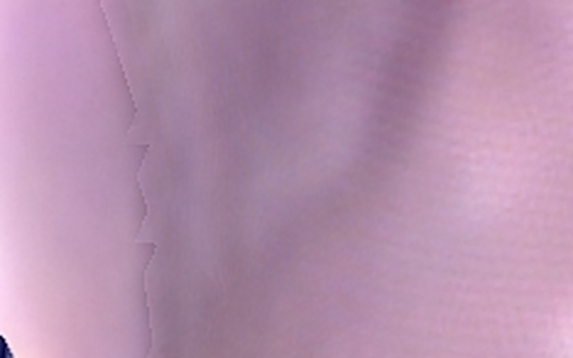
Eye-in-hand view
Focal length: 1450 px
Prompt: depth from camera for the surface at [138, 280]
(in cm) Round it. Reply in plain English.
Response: Roughly 28 centimeters.

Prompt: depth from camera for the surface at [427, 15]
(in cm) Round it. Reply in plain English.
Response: Roughly 40 centimeters.

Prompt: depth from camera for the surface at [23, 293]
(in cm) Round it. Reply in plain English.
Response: Roughly 28 centimeters.

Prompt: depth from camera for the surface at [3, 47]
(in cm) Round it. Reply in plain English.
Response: Roughly 26 centimeters.

